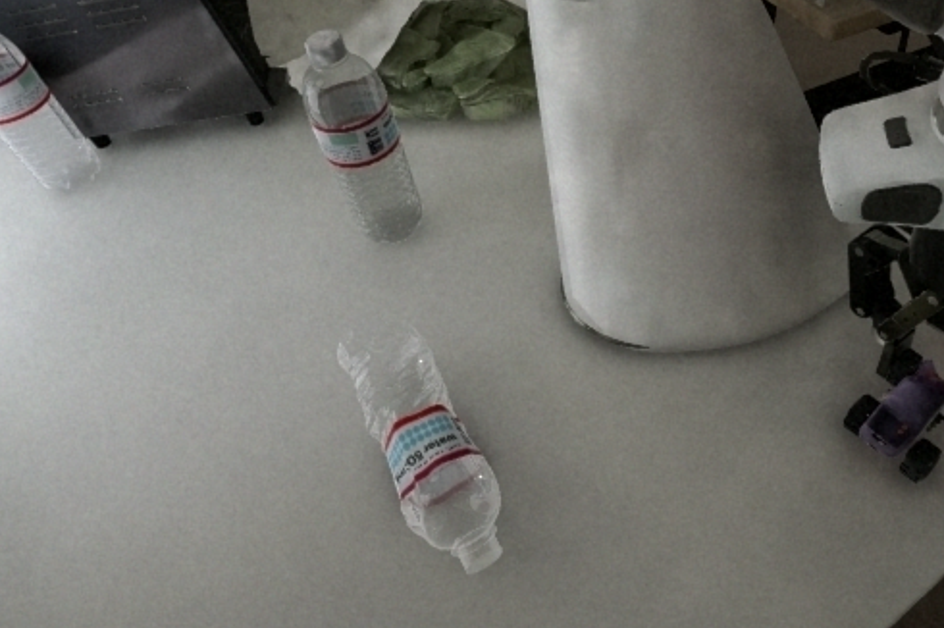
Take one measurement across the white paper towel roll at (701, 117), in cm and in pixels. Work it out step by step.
Physical size ≈ 16.5 cm
Edges: (543, 139), (807, 104)
Size in pixels = √((807 − 543)² + (139 − 104)²) = 266 px
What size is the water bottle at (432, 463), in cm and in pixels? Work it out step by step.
Physical size ≈ 18.6 cm
Edges: (361, 321), (484, 567)
Size in pixels = √((484 − 361)² + (567 − 321)²) = 275 px
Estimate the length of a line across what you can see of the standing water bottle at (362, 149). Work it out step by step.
Physical size ≈ 6.1 cm
Edges: (327, 161), (400, 137)
Size in pixels = √((400 − 327)² + (161 − 137)²) = 77 px
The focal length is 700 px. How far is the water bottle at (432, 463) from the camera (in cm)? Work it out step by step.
Distance from the camera = focal length × physical size ÷ size in pixels = 700 × 18.6 ÷ 275 = 47.3 cm
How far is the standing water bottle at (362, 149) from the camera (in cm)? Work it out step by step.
Distance from the camera = focal length × physical size ÷ size in pixels = 700 × 6.1 ÷ 77 = 55.5 cm
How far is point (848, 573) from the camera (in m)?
0.40
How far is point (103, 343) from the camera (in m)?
0.59
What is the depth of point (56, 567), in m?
0.47
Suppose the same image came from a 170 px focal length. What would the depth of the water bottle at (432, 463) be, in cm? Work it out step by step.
Distance from the camera = focal length × physical size ÷ size in pixels = 170 × 18.6 ÷ 275 = 11.5 cm
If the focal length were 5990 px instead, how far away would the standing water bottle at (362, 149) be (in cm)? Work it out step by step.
Distance from the camera = focal length × physical size ÷ size in pixels = 5990 × 6.1 ÷ 77 = 474.5 cm
